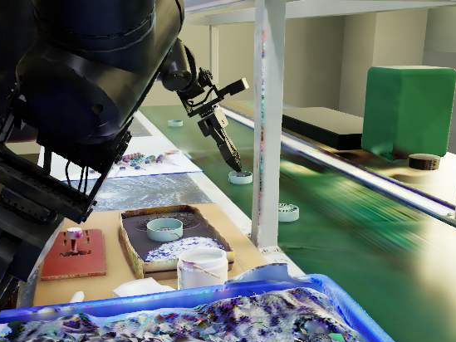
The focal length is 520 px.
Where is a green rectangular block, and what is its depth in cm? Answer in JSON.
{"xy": [400, 111], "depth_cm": 152.5}
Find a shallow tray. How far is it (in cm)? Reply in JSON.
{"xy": [127, 221], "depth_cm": 103.1}
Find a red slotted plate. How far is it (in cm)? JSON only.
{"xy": [53, 271], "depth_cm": 84.0}
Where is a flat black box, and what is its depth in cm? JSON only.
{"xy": [334, 130], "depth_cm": 177.9}
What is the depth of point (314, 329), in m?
0.549
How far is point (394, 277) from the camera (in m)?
0.852
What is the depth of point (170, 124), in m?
2.279
